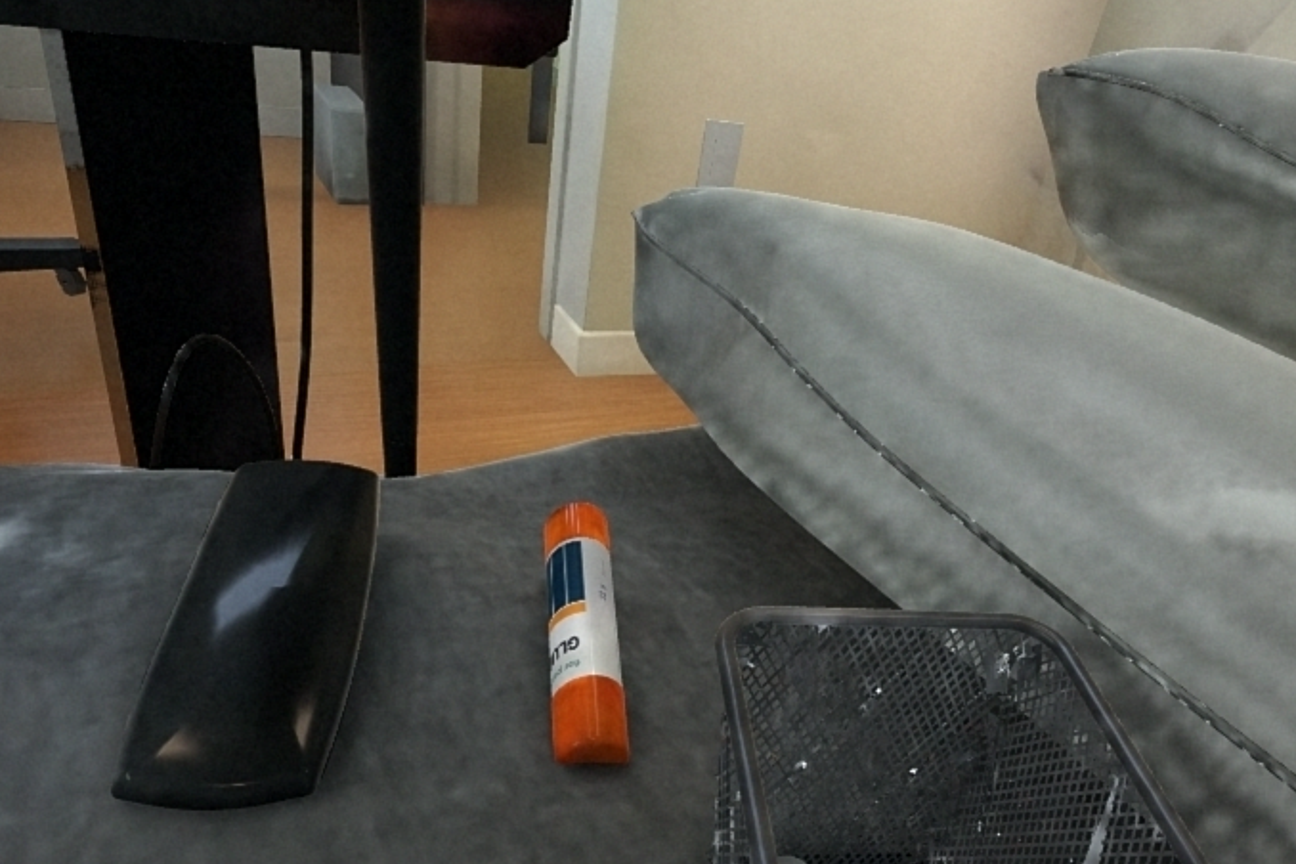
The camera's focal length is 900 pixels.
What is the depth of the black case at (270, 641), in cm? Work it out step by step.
Real span ≈ 6.4 cm
Endpoints: (170, 613), (357, 666)
Span in the image = √((357 - 170)² + (666 - 613)²) = 194 px
Distance = focal length × real span / span in the image = 900 × 6.4 / 194 = 29.7 cm
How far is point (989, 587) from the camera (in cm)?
29.0
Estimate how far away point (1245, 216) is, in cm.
44.9
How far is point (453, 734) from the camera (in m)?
0.316
